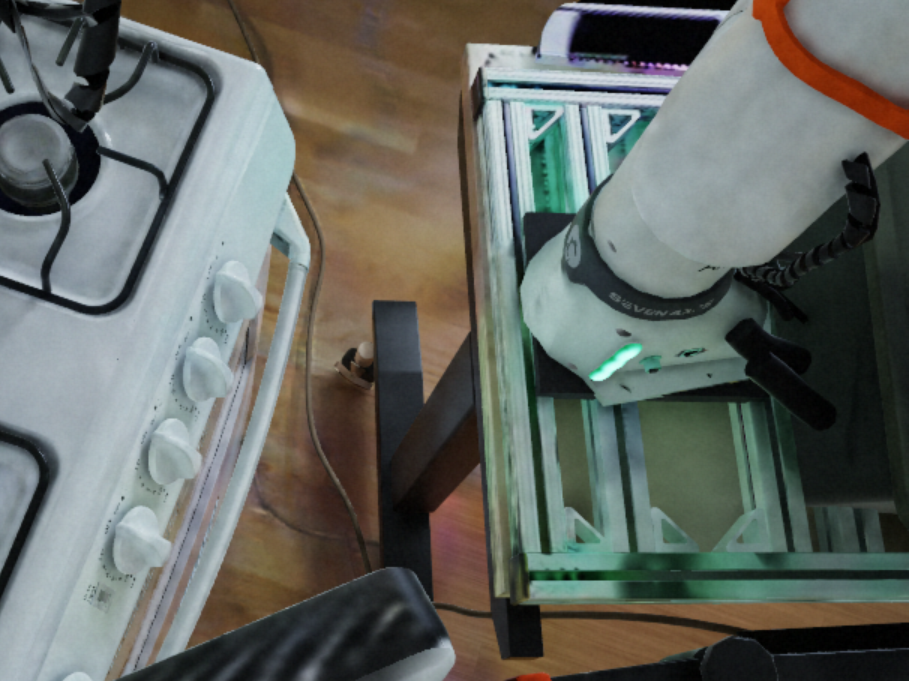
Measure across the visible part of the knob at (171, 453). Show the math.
Actual span ≈ 3.4 cm
Endpoints: (148, 466), (188, 444)
Span in pixels = √((188 - 148)² + (466 - 444)²) = 46 px
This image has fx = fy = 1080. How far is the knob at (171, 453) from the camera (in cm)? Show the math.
Depth = focal length · actual span / span in pixels = 1080 · 3.4 / 46 = 79.8 cm
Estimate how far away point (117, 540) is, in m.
0.774
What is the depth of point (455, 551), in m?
1.716
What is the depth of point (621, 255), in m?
0.784
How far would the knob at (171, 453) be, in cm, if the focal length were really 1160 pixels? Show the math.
Depth = focal length · actual span / span in pixels = 1160 · 3.4 / 46 = 85.7 cm
